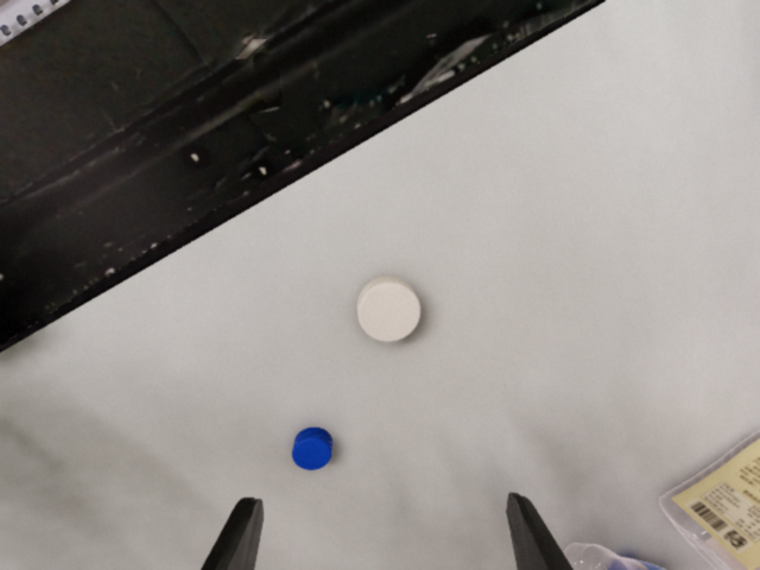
Question: Please state the horizontal and vertical adjustment that aligns the gripper's axis with the white bottle cap located at (380, 311). Measure in centimeters.
Answer: Left 0.1 cm, up 3.0 cm.

Question: Please state the horizontal and vertical adjustment that aligns the gripper's axis with pixel (618, 173). Measure in centimeters.
Answer: Right 15.9 cm, up 11.9 cm.

Question: do i go right to grab pixel (105, 360)?
Answer: No.

